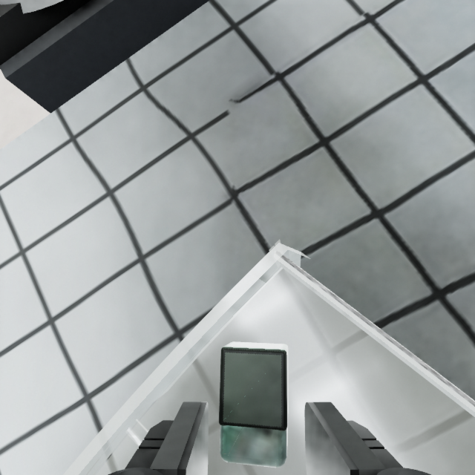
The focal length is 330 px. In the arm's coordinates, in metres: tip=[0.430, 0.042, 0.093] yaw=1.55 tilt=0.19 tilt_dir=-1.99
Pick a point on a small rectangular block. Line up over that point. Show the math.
Small rectangular block: at (266, 418)
Where the gripper would land: (260, 441)
Error right in the image: about 0.002 m
Error up in the image: about 0.006 m
Image right, in the arm's axes = (cos(yaw), sin(yaw)) = (cos(1.55), sin(1.55)) = (0.021, 1.000)
Image up, in the arm's axes = (-sin(yaw), cos(yaw)) = (-1.000, 0.021)
Move = error right * image right + error up * image up = 0.002 * (0.021, 1.000) + 0.006 * (-1.000, 0.021) = (-0.006, 0.002) m
Target = tip + move = (0.430, 0.042) + (-0.006, 0.002) = (0.424, 0.044) m
Distance to move = sqrt((-0.006)^2 + 0.002^2) = 0.006 m
Lined up before moving (within 0.02 m)? 0.006 < 0.02, so yes
